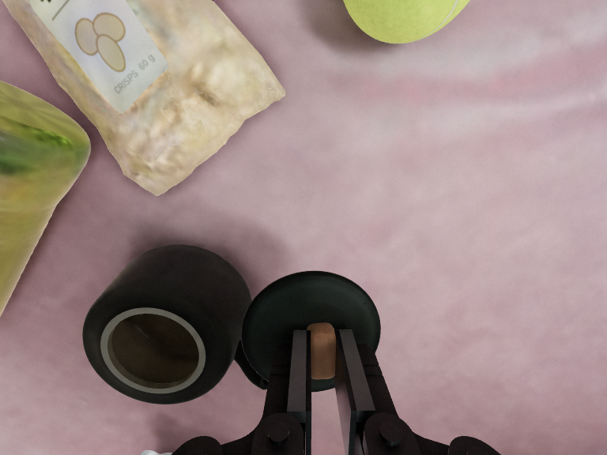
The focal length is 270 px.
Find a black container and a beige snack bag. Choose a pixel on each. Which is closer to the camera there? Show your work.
Black container: pixel (170, 333), depth ≈ 20.9 cm
Beige snack bag: pixel (116, 66), depth ≈ 13.7 cm
Comparison: 13.7 < 20.9
Closer: beige snack bag
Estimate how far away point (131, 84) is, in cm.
13.8
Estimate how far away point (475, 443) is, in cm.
6.4
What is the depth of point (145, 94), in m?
0.139
